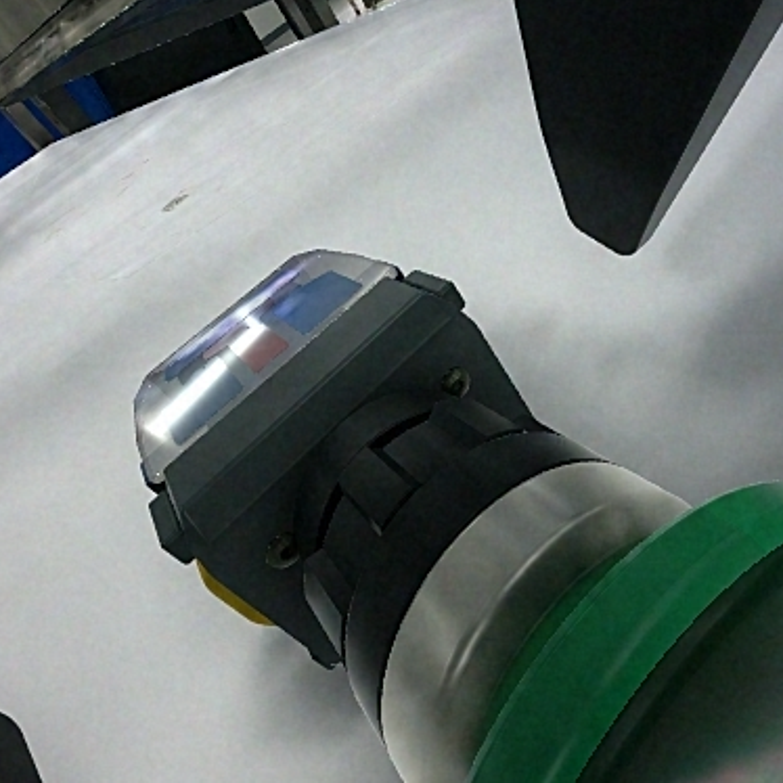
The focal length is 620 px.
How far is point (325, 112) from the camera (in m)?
0.30
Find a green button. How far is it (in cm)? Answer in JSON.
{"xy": [273, 421], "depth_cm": 6.3}
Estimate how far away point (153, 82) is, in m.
1.50
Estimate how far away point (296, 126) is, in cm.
30.9
